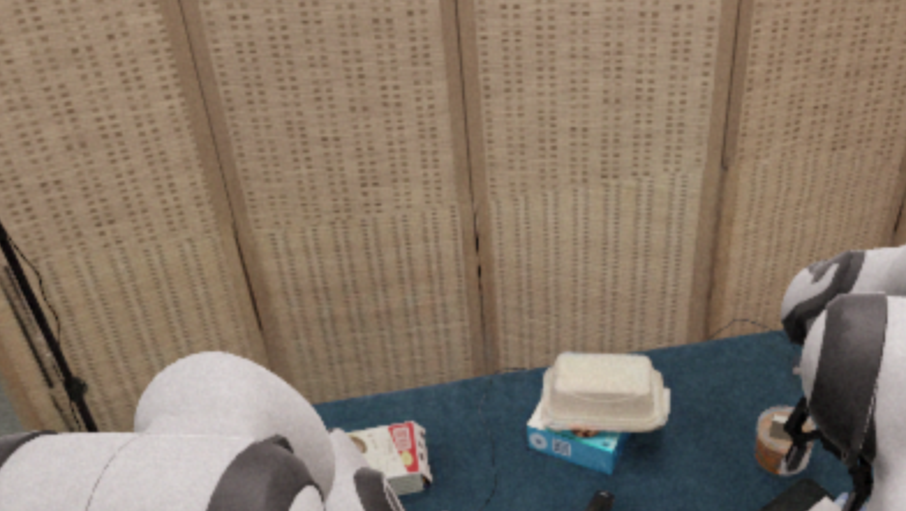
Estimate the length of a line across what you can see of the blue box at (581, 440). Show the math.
True span ≈ 15.1 cm
Edges: (527, 423), (621, 454)
Span in pixels = sqrt((621 - 527)^2 + (454 - 423)^2) = 99 px
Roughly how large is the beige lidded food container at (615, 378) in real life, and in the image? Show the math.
True span ≈ 19.4 cm
Edges: (543, 389), (670, 394)
Span in pixels = sqrt((670 - 543)^2 + (394 - 389)^2) = 127 px
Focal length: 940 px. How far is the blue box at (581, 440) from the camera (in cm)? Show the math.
Depth = focal length * true span / span in pixels = 940 * 15.1 / 99 = 143.4 cm
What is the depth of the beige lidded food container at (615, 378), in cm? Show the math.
Depth = focal length * true span / span in pixels = 940 * 19.4 / 127 = 143.6 cm
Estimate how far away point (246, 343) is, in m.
2.103
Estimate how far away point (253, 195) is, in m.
1.885
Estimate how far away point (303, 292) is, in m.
2.046
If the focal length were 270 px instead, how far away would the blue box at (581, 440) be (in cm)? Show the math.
Depth = focal length * true span / span in pixels = 270 * 15.1 / 99 = 41.2 cm
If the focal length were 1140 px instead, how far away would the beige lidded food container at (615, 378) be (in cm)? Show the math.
Depth = focal length * true span / span in pixels = 1140 * 19.4 / 127 = 174.1 cm
